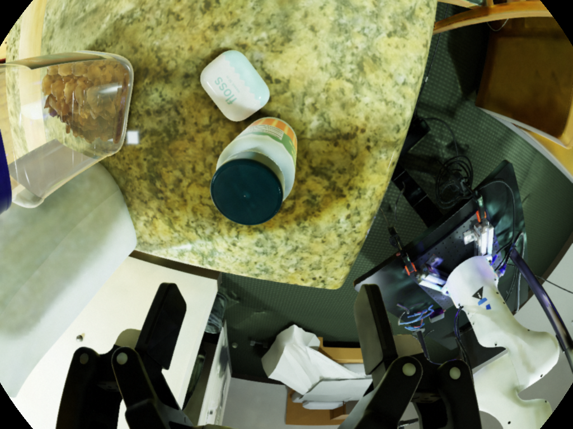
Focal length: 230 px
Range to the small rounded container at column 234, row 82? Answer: About 158 mm.
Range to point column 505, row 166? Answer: About 394 mm.
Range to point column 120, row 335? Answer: About 68 mm.
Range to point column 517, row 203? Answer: About 444 mm.
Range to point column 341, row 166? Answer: About 215 mm.
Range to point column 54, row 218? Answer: About 144 mm.
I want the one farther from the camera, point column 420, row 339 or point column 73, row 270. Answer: It would be point column 420, row 339.
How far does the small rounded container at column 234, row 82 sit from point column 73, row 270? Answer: 243 mm or so.
